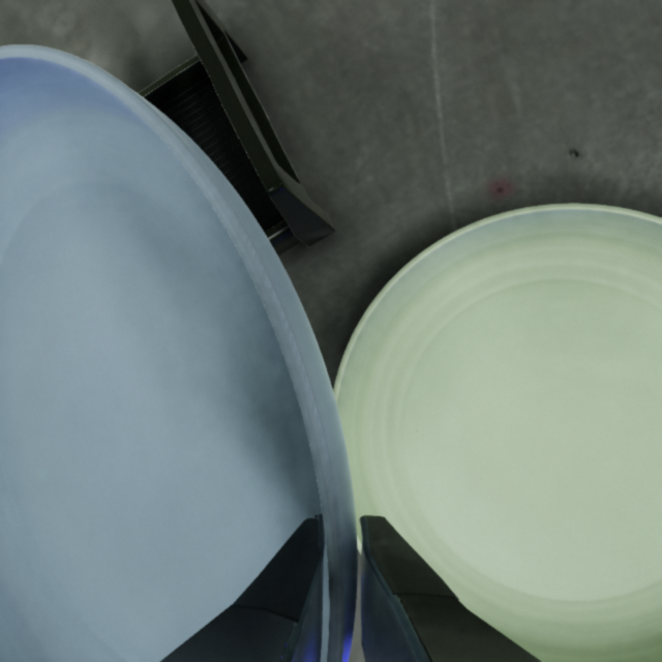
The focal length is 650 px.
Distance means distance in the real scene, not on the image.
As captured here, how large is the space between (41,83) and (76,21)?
27.2cm

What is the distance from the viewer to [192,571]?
0.548 feet

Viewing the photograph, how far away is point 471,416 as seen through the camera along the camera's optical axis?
29.8 cm

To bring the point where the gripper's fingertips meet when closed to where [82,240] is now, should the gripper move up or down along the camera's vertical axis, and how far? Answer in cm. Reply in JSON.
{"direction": "up", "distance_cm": 6.7}

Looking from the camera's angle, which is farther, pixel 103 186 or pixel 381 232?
pixel 381 232

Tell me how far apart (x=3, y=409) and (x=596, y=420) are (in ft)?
0.77

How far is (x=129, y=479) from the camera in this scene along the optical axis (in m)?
0.18

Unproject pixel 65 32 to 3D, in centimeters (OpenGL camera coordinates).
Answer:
(-15.5, 17.4, -38.2)

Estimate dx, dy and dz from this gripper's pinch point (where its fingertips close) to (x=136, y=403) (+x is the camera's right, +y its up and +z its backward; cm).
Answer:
(-5.3, 2.3, -4.2)

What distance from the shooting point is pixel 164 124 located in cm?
11.3

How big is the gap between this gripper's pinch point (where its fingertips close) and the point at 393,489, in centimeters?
17.8

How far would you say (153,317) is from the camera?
16.1 cm

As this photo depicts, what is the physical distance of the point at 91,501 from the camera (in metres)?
0.19

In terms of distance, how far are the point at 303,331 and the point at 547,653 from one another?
23.1 cm

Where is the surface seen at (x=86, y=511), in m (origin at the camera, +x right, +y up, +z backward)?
(-0.073, -0.054, -0.196)

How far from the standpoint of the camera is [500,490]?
0.958 feet

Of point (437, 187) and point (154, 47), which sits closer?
point (437, 187)

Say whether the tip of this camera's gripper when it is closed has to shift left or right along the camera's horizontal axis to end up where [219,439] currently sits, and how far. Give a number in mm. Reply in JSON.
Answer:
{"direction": "left", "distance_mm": 28}

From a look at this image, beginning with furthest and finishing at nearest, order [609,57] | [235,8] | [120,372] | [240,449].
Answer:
[235,8]
[609,57]
[120,372]
[240,449]

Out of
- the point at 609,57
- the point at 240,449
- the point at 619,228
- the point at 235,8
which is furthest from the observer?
the point at 235,8

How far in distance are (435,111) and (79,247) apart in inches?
8.08

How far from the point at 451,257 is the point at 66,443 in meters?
0.18

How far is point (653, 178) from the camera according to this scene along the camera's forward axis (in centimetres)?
29.1

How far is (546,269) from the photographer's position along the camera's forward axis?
0.965 feet

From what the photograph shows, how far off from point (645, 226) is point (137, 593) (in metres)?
0.23

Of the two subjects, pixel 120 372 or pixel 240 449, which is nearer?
pixel 240 449

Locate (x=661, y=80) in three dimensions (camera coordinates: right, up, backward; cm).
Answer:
(14.9, 11.3, -29.4)
